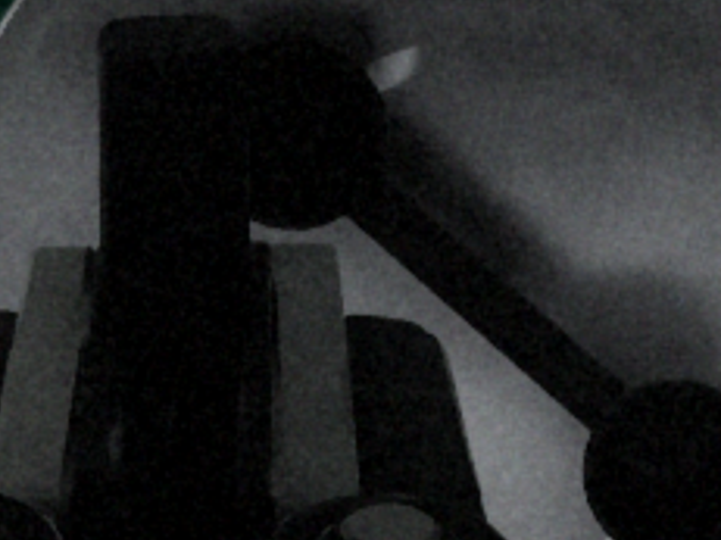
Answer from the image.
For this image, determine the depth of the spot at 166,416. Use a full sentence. From the lens, the spot at 166,416 is about 4.9 inches away.
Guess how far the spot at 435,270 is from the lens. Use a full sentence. Along the camera's viewing axis, the spot at 435,270 is 9.4 inches out.
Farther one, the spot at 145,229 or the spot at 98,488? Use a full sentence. Of the pair the spot at 145,229 and the spot at 98,488, the one farther out is the spot at 145,229.
